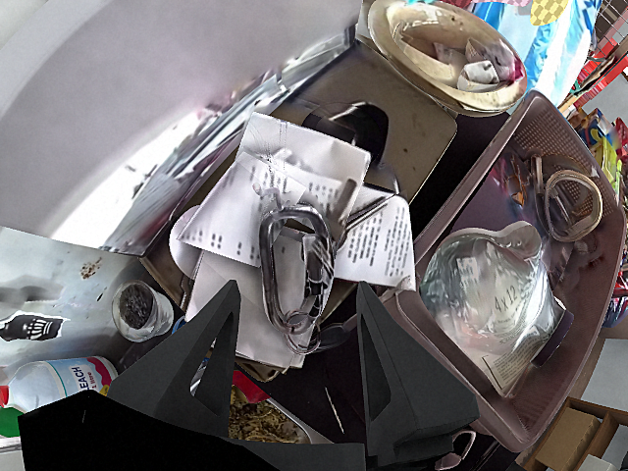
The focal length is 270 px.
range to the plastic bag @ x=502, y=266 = 18 centimetres
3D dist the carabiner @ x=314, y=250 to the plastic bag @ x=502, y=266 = 16 centimetres
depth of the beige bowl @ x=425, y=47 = 26 centimetres
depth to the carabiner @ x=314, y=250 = 14 centimetres
